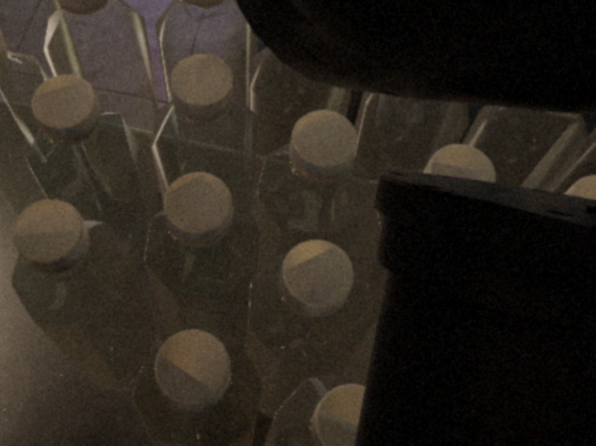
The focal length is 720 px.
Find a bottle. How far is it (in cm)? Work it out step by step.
Position in the image: (97, 342)
Opposite edges: (49, 337), (140, 283)
Span in pixels = √((140 - 49)² + (337 - 283)²) = 106 px
Physical span ≈ 5.2 cm
Depth = focal length · physical span / span in pixels = 720 · 5.2 / 106 = 35.3 cm
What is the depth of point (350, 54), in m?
0.156
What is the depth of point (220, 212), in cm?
30.3
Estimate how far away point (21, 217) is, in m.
0.301
